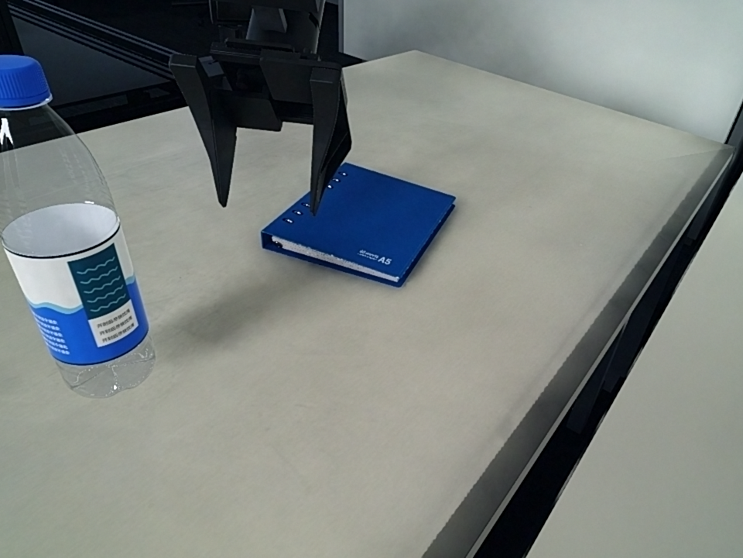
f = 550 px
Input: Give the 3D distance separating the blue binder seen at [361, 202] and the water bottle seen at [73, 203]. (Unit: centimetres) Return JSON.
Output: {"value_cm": 34.1}
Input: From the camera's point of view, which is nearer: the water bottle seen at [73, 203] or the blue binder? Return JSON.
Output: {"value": "water bottle"}
